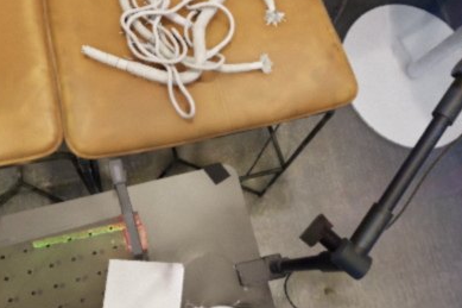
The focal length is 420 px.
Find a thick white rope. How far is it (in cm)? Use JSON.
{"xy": [107, 58], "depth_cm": 59.8}
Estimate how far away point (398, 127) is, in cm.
153.5
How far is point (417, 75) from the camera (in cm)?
157.3
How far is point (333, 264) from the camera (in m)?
0.391
